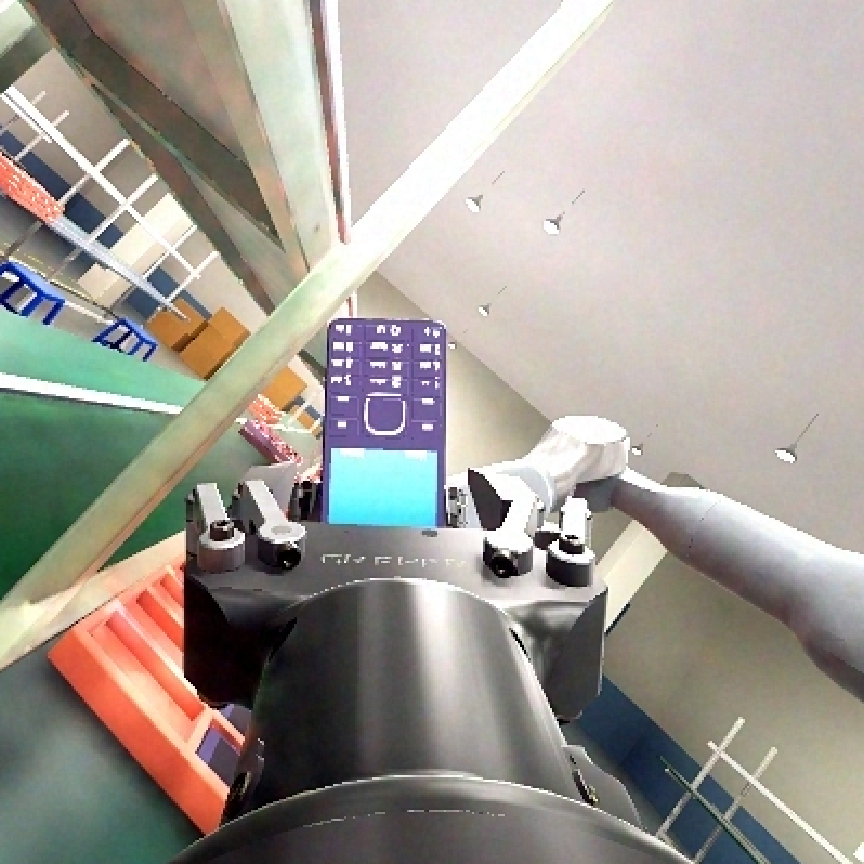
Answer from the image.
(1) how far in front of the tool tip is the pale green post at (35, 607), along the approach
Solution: 18.6 cm
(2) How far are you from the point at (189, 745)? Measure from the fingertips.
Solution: 42.8 cm
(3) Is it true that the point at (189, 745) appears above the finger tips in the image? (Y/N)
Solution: N
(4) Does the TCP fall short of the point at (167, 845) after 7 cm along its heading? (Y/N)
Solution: Y
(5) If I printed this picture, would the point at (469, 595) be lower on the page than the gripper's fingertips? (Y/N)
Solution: Y
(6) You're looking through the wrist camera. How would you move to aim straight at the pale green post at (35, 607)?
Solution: 28.3 cm to the left, 18.0 cm down
